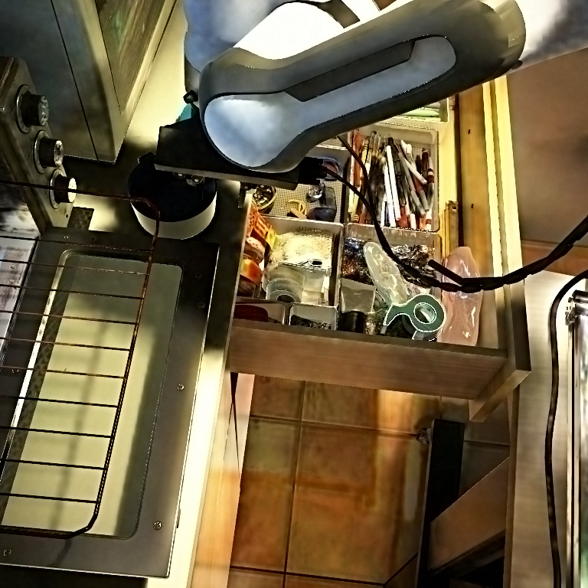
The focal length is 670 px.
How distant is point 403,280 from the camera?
981mm

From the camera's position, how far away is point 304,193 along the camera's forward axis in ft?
3.686

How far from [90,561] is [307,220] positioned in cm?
61.4

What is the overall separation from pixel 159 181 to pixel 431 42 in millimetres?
539

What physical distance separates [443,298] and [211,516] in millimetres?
468

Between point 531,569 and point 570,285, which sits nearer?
point 531,569

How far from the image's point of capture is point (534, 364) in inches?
37.01

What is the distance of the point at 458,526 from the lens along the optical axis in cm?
121.7

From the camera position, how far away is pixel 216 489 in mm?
876

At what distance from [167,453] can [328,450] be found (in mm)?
1078

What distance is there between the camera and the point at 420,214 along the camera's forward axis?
41.93 inches

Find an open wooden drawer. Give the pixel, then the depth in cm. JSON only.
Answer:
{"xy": [464, 369], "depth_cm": 89.2}

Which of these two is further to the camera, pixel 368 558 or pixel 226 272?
pixel 368 558

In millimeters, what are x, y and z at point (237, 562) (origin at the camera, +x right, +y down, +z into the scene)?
(-128, 610, 1515)

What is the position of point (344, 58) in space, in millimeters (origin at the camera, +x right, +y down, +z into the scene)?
(32, -147, 415)

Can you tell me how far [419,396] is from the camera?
1.737 m

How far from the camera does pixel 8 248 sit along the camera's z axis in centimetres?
72.5

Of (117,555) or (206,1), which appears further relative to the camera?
(117,555)
